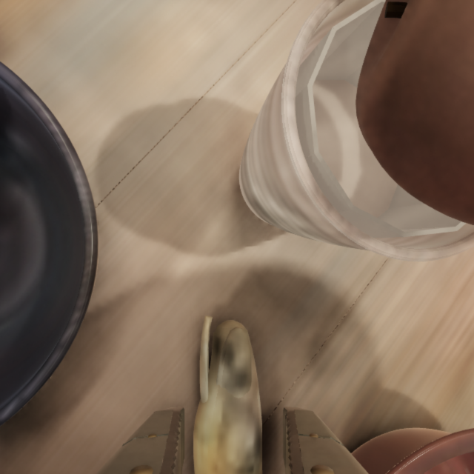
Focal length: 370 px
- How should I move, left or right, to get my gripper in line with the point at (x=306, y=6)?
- right
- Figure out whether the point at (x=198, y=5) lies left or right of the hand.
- left
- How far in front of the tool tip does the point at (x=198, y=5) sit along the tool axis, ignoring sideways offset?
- 2.3 centimeters
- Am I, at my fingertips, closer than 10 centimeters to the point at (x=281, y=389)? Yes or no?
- yes
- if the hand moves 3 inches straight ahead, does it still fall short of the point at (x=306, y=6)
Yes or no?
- no
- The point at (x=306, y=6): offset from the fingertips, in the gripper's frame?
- right: 4.3 centimeters; up: 23.5 centimeters; forward: 3.9 centimeters
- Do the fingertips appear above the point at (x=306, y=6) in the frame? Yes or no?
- no
